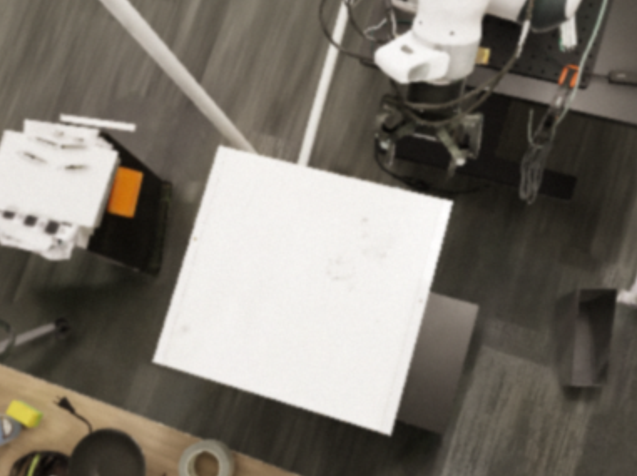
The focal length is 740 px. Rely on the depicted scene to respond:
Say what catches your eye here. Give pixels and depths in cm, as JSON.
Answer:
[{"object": "white shelf cabinet", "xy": [261, 308], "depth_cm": 93.2}]

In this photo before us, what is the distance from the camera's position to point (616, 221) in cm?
227.8

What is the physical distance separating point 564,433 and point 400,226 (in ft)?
4.948

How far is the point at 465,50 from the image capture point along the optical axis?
3.084 feet

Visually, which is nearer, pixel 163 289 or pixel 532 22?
pixel 532 22

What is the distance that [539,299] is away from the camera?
7.411 feet

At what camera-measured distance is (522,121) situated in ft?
7.767

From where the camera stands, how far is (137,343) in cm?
237.1

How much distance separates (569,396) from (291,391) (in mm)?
1523

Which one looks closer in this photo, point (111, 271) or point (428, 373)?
point (428, 373)

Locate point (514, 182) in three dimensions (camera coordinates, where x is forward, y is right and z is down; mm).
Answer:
(2211, 574, -162)

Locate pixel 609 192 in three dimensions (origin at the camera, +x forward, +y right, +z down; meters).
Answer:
(2.296, 0.881, -0.137)

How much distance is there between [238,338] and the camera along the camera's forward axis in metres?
0.929

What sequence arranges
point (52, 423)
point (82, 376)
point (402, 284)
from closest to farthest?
point (402, 284), point (52, 423), point (82, 376)

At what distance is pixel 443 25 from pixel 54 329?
1.798m

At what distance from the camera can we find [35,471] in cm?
159.4

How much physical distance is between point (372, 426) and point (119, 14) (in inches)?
30.36

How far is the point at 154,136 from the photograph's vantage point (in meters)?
2.499
